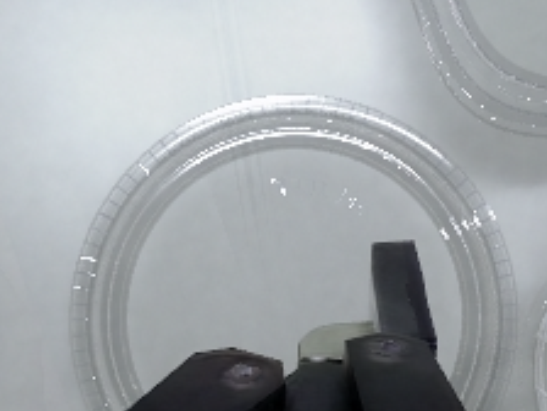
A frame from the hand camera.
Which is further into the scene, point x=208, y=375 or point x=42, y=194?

Point x=42, y=194

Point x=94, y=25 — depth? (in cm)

28.2 cm

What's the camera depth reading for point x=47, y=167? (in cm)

28.1 cm

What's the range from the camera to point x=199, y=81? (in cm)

28.3 cm

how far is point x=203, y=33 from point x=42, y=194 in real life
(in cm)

6.4 cm

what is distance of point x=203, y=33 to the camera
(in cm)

28.3 cm

